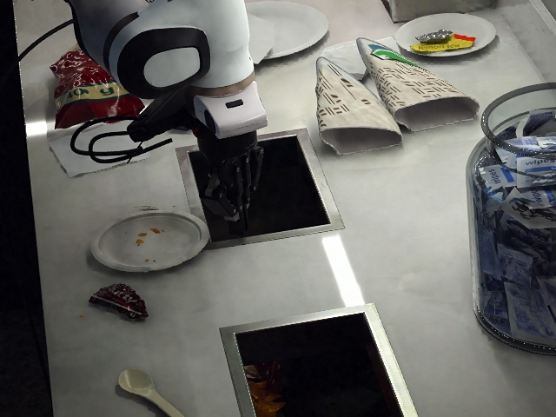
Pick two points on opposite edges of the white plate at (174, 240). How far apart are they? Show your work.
Physical size ~ 15.1 cm
Opposite edges: (92, 241), (208, 241)
Apparent size = 208 - 92 = 116 px
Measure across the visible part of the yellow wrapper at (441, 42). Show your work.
Physical size ~ 9.9 cm
Opposite edges: (411, 47), (475, 38)
Apparent size = sqrt((475 - 411)**2 + (47 - 38)**2) = 65 px
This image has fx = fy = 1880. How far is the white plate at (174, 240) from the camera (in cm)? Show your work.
Distance = focal length * physical size / apparent size = 1880 * 15.1 / 116 = 244.7 cm
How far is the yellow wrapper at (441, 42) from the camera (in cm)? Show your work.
Distance = focal length * physical size / apparent size = 1880 * 9.9 / 65 = 286.3 cm
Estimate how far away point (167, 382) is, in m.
2.133
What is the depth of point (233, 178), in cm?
233.0
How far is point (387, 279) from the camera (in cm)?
228.2
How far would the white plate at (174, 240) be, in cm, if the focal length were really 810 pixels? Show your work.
Distance = focal length * physical size / apparent size = 810 * 15.1 / 116 = 105.4 cm
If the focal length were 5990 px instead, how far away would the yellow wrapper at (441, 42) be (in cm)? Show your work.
Distance = focal length * physical size / apparent size = 5990 * 9.9 / 65 = 912.3 cm
